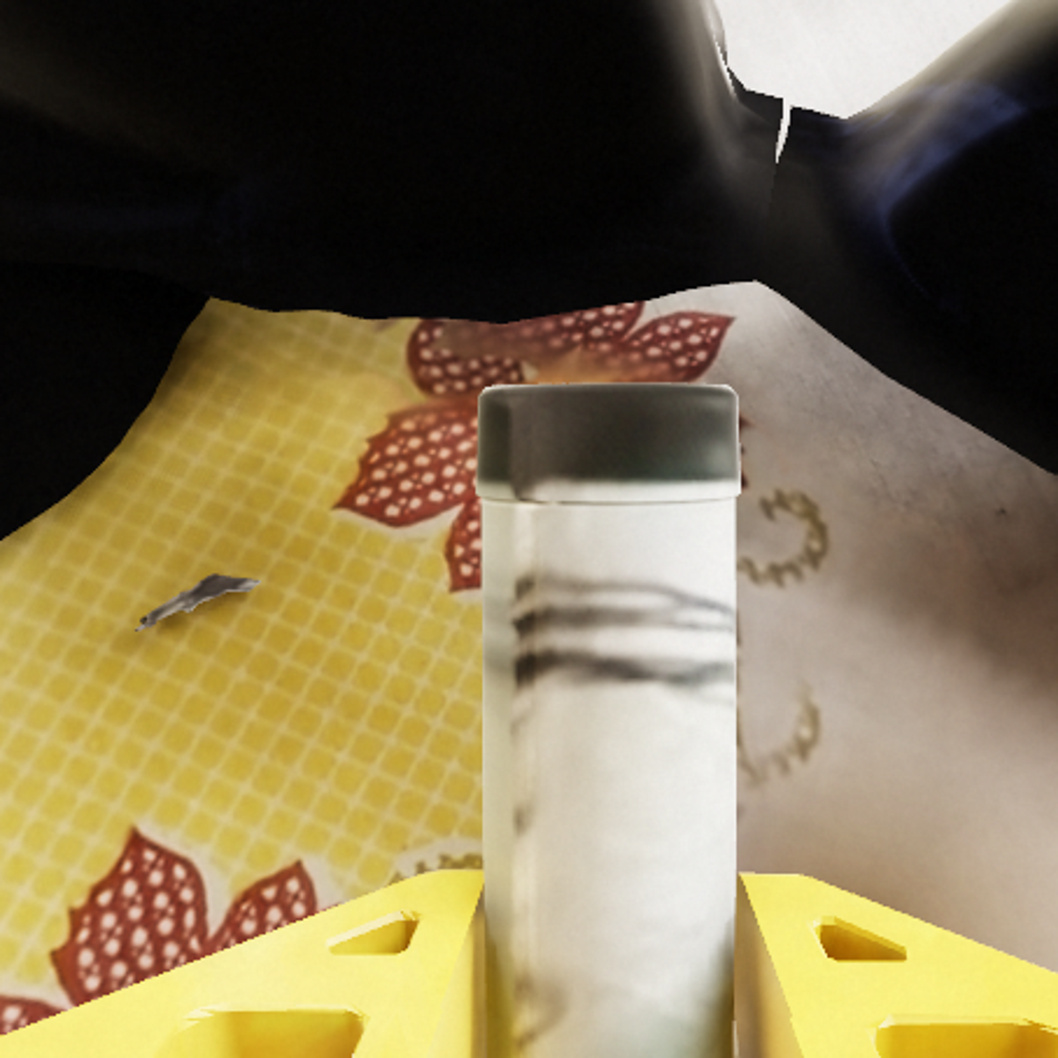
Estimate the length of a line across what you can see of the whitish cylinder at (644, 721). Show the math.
Physical size: about 1.7 cm
Opposite edges: (482, 721), (735, 721)
Size in the image = 735 - 482 = 253 px
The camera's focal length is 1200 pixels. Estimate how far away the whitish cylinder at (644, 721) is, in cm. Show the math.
Depth = focal length * physical size / size in the image = 1200 * 1.7 / 253 = 8.1 cm
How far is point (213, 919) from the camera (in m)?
0.174
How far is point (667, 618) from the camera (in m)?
0.078
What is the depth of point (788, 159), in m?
0.192
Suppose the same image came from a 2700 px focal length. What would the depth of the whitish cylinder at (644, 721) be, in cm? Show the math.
Depth = focal length * physical size / size in the image = 2700 * 1.7 / 253 = 18.1 cm
